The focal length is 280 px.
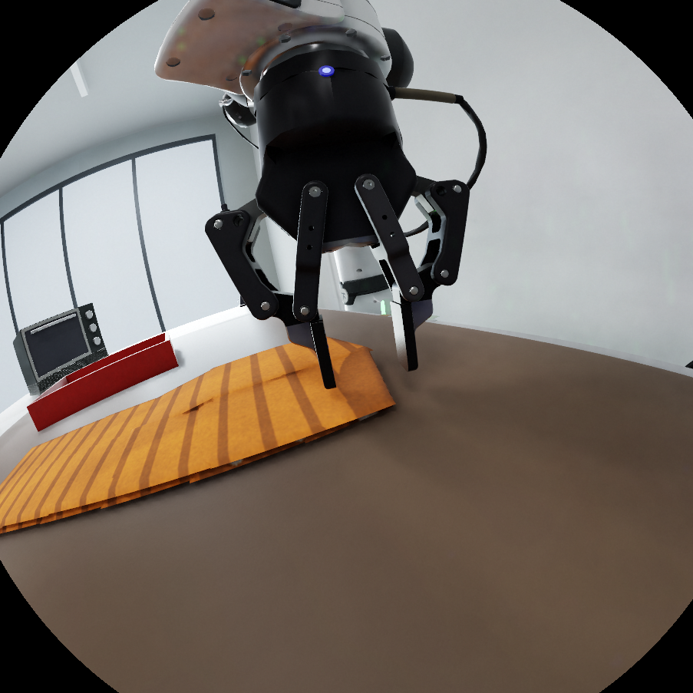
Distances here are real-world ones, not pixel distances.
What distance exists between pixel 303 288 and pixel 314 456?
0.081 meters

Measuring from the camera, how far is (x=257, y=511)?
9.9 centimetres

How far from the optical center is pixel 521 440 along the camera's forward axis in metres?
0.104

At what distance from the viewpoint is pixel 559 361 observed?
0.159m

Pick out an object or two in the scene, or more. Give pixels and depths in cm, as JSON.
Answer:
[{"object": "box", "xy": [60, 397], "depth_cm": 26.2}, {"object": "polo shirt", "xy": [240, 417], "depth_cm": 16.0}]

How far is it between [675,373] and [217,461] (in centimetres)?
28.8

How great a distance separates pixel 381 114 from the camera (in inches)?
3.86

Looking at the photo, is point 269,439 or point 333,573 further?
point 269,439

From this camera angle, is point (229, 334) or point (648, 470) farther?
point (229, 334)

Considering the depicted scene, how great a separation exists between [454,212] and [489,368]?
0.348 ft

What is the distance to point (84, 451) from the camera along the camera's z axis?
0.147m

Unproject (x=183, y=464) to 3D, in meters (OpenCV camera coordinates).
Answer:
(-0.086, 0.060, 0.122)

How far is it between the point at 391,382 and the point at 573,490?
13.4 cm

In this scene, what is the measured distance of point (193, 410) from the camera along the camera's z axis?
0.595 feet

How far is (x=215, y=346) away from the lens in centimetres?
46.0

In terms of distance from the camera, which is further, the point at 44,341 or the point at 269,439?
the point at 44,341

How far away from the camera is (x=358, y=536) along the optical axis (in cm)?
8.1

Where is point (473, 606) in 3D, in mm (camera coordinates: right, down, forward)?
(33, 68, 46)
